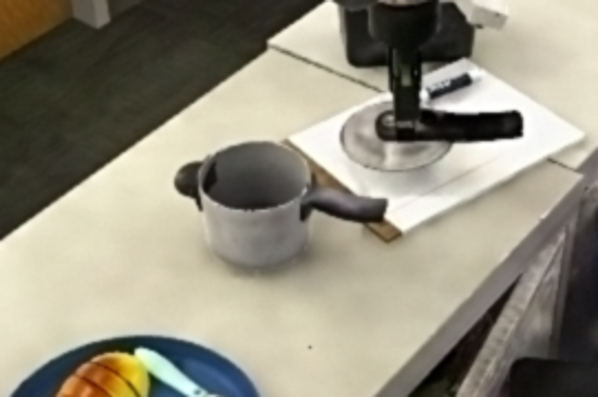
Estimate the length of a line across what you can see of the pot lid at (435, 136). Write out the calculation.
Real span ≈ 20.4 cm
Opposite edges: (339, 136), (520, 136)
Span in the image = 520 - 339 = 181 px
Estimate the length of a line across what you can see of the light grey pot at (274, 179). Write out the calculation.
Real span ≈ 12.8 cm
Opposite edges: (258, 141), (305, 248)
Span in the image = √((305 - 258)² + (248 - 141)²) = 117 px
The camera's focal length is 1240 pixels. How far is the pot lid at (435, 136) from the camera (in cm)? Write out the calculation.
Distance = focal length · real span / span in the image = 1240 · 20.4 / 181 = 139.8 cm
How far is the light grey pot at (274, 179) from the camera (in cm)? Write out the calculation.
Distance = focal length · real span / span in the image = 1240 · 12.8 / 117 = 135.7 cm
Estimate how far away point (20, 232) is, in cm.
136.8
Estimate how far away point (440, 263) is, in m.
1.326
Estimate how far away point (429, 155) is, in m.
1.382
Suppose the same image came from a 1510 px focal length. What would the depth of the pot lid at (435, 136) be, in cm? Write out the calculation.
Distance = focal length · real span / span in the image = 1510 · 20.4 / 181 = 170.2 cm
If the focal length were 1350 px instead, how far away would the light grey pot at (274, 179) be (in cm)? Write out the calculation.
Distance = focal length · real span / span in the image = 1350 · 12.8 / 117 = 147.7 cm
